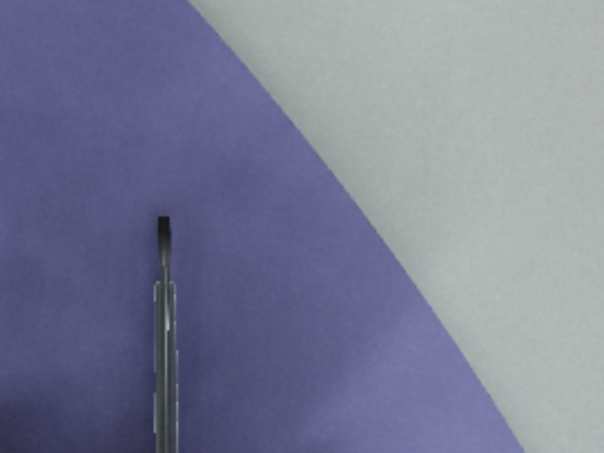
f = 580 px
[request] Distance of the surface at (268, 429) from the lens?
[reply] 5.3 in
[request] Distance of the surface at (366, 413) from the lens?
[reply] 5.6 in
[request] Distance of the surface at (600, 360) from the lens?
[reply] 6.6 in
